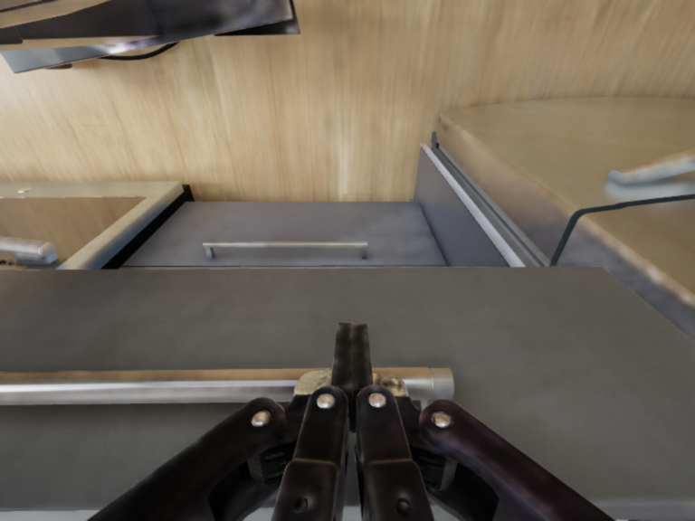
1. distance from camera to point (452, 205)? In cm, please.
About 62.2cm from the camera.
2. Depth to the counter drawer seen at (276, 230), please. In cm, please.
That's 75.4cm.
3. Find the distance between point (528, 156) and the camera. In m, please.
Close to 0.470m.
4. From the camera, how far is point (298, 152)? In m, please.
About 0.880m.
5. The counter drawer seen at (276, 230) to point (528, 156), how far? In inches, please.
Approximately 21.1in.
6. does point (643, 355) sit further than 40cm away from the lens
nope
